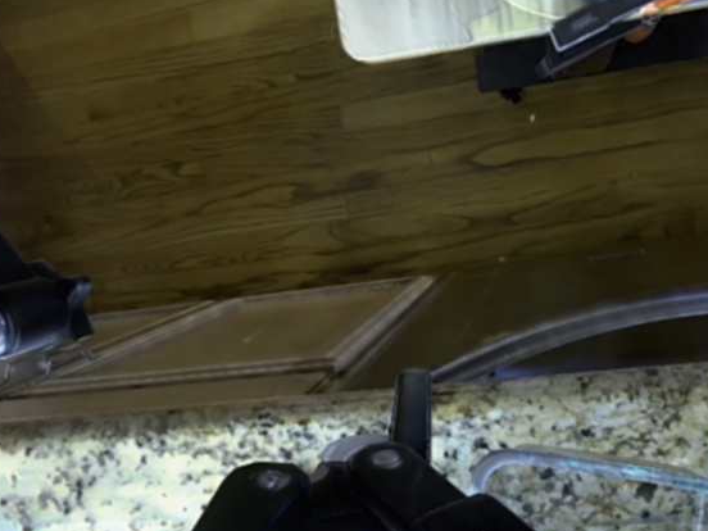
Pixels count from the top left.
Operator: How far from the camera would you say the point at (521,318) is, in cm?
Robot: 73.9 centimetres
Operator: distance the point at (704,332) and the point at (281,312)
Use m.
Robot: 0.749 metres
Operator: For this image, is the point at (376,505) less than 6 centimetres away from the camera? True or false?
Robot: False
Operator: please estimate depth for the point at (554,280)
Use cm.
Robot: 93.9 centimetres
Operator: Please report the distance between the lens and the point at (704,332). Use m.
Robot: 0.554 metres
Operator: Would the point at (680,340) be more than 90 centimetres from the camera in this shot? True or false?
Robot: False
